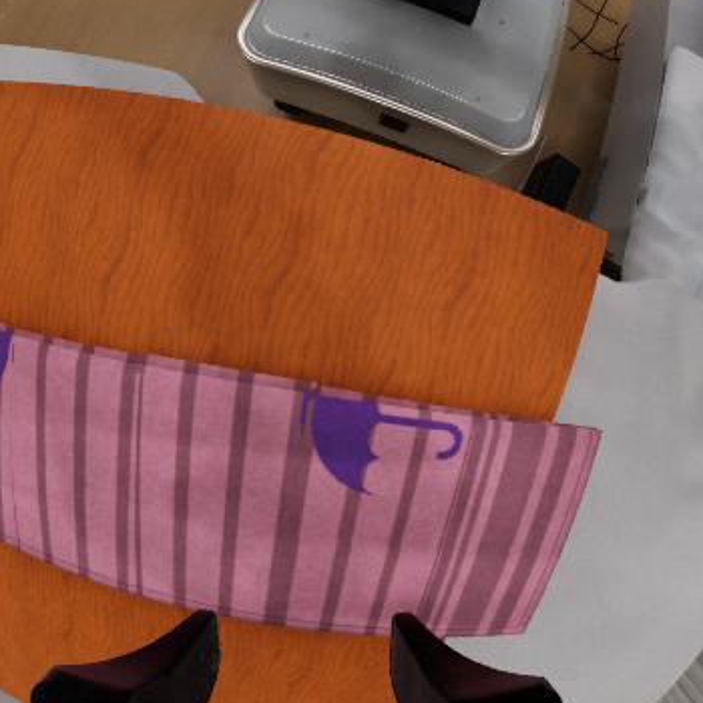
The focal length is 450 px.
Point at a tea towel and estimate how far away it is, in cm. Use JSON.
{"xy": [280, 541], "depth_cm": 20.6}
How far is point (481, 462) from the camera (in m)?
0.199
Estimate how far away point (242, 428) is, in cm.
19.9
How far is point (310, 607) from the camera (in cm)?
21.1
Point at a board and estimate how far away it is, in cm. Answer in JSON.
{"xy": [503, 292], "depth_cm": 19.8}
